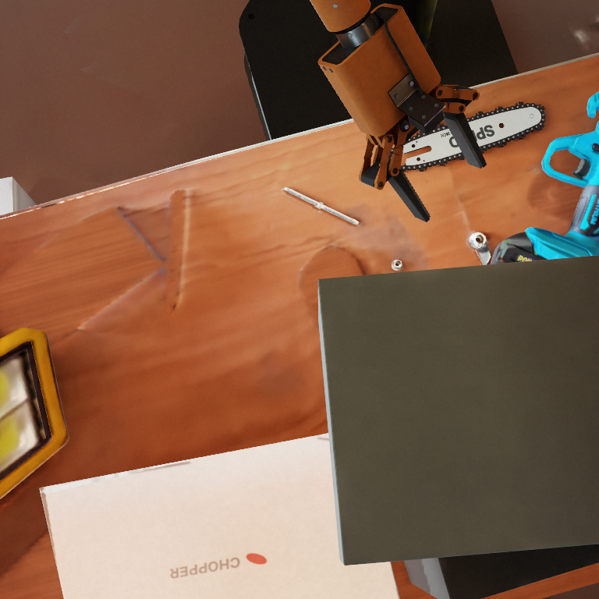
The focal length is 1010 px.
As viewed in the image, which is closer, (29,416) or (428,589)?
(428,589)

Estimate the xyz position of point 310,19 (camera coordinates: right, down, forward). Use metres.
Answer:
(0.020, -0.521, 1.878)

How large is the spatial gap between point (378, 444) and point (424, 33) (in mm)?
1139

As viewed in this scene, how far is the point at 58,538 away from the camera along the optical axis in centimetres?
90.7

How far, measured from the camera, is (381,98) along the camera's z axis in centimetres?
90.0

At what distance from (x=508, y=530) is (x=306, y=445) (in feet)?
0.961

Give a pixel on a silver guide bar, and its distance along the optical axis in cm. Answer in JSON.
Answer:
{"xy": [519, 121], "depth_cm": 119.4}

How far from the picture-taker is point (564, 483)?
0.654 meters

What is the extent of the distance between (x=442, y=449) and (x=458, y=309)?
3.74 inches

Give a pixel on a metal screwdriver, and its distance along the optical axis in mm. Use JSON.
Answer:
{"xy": [310, 200], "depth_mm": 1174}

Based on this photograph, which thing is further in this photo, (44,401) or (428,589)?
(44,401)

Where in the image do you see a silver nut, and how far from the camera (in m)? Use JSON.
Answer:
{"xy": [481, 251], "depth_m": 1.159}

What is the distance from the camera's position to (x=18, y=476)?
42.10 inches

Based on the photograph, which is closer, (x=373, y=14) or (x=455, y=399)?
(x=455, y=399)

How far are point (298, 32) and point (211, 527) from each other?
119.9 cm

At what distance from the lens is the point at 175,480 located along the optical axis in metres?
0.913

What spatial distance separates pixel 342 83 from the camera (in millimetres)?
883

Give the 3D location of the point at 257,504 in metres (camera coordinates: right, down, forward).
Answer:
(-0.037, 0.183, 0.903)

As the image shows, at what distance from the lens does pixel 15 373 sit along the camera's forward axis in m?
1.101

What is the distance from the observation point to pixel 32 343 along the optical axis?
43.44 inches
